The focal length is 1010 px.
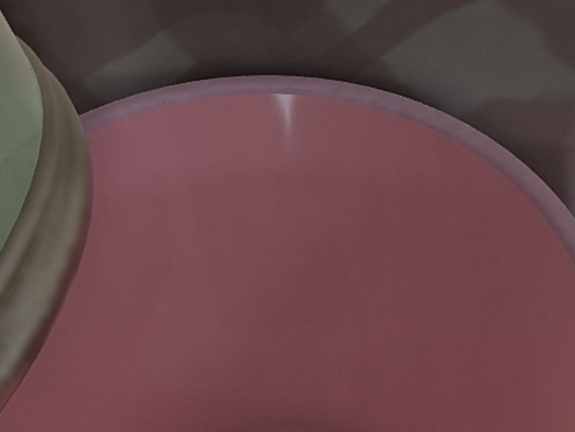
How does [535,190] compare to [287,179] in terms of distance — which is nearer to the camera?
[535,190]

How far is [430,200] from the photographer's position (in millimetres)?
101

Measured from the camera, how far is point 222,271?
119 mm

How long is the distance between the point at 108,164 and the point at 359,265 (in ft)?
0.103

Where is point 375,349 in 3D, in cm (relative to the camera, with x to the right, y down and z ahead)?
(1.1, 1.7, 12.5)

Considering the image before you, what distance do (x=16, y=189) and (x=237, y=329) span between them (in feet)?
0.201

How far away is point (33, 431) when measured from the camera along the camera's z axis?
0.111 metres

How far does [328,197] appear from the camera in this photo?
0.109m

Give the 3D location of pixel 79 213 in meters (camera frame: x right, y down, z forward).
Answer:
(-0.015, 0.000, 0.074)

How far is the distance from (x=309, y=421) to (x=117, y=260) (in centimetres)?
4.5

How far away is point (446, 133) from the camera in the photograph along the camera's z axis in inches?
3.70

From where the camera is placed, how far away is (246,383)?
135mm

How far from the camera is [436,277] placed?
10.9cm

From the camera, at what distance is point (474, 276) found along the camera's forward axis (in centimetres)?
10.3

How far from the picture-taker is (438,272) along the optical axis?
0.354 feet

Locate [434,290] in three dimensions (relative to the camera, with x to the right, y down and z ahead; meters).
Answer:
(0.016, 0.008, 0.110)

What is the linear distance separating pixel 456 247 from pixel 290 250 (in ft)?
0.071

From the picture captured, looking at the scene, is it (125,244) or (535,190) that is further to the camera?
(125,244)

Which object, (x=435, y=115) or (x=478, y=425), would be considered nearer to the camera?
(x=435, y=115)

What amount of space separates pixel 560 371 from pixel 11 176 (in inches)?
2.00
